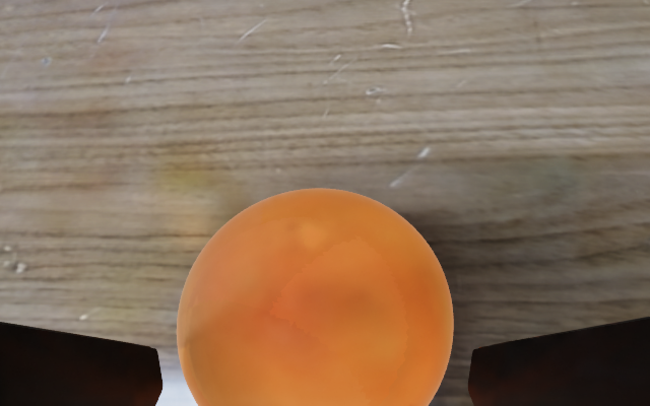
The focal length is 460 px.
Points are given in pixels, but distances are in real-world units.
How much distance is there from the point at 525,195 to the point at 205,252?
0.420 ft

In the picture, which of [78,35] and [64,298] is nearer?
[64,298]

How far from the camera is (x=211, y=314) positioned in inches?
4.25

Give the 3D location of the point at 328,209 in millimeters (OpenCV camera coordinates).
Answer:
(1, 2, 118)

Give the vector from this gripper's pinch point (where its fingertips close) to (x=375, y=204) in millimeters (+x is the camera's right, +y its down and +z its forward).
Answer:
(16, -38, 21)

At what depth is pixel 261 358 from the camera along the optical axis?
0.100 metres

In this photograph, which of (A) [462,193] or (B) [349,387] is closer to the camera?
(B) [349,387]

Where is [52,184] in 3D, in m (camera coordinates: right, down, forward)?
(-0.113, -0.008, 0.189)

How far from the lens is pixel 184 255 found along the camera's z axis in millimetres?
179

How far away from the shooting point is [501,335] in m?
0.166

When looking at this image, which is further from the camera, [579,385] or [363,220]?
[363,220]

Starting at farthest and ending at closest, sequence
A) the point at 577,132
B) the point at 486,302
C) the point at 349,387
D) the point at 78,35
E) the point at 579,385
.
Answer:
1. the point at 78,35
2. the point at 577,132
3. the point at 486,302
4. the point at 349,387
5. the point at 579,385

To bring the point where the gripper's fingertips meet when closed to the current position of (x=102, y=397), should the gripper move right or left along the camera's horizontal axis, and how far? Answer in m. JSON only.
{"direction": "left", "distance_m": 0.036}

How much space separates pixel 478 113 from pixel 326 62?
0.229ft

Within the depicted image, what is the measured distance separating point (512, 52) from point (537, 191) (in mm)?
65

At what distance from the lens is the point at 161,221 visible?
0.183 m

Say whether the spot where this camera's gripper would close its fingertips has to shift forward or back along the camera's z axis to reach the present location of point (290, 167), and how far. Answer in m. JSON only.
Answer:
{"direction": "forward", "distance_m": 0.083}

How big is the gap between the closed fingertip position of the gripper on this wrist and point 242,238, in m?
0.036

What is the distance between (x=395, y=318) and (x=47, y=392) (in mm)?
68

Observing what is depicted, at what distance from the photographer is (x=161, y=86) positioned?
0.663 feet

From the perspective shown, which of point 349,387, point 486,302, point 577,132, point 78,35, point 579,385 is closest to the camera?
point 579,385

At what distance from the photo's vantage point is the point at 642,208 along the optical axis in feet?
0.589

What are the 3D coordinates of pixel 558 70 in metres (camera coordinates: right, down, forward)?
(0.102, -0.058, 0.199)

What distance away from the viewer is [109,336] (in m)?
0.170

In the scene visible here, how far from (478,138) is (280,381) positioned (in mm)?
135

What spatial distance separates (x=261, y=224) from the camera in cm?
11.7

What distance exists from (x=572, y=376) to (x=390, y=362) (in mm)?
44
